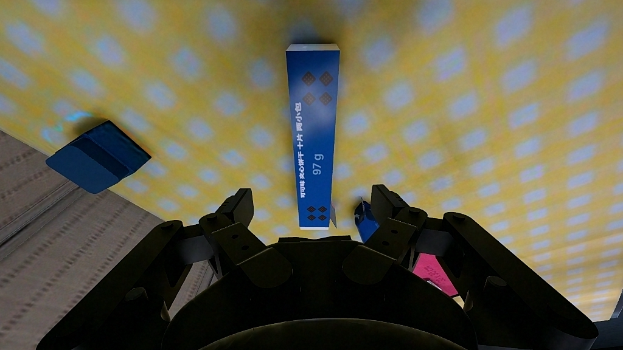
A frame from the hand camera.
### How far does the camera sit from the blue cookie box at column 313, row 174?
It's 259 millimeters away.

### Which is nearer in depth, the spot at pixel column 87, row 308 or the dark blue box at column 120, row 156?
The nearer one is the spot at pixel column 87, row 308.

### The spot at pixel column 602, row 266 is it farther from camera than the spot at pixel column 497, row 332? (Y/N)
Y

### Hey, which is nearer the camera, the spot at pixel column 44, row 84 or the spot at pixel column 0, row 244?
Pretty sure it's the spot at pixel column 44, row 84.

